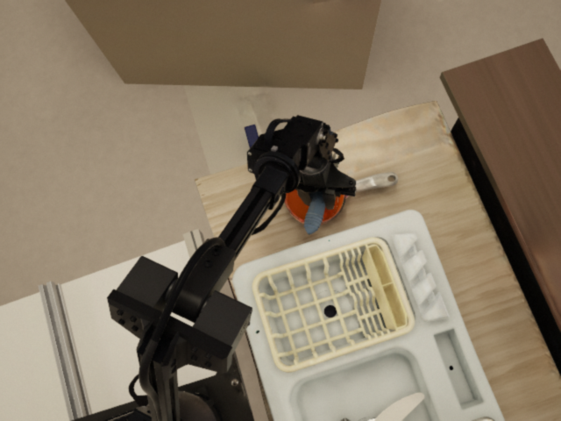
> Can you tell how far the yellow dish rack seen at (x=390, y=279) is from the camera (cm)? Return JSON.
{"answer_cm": 73.2}
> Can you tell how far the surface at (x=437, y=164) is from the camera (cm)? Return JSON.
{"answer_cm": 85.8}
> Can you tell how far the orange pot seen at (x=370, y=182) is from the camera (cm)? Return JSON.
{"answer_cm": 82.4}
